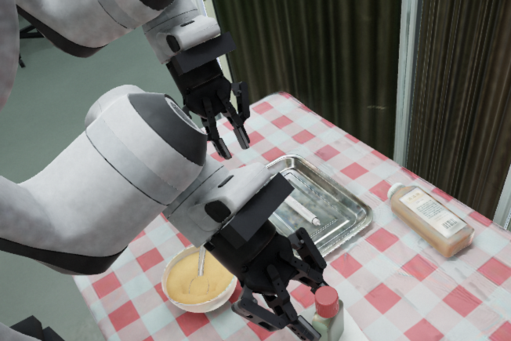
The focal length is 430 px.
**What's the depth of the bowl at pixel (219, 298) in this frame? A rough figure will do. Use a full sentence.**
The bowl at pixel (219, 298) is at a depth of 62 cm.

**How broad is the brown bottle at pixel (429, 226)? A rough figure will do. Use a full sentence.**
Measured across, the brown bottle at pixel (429, 226) comes to 6 cm.

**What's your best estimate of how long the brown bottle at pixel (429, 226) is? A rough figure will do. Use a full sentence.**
The longest side of the brown bottle at pixel (429, 226) is approximately 14 cm.

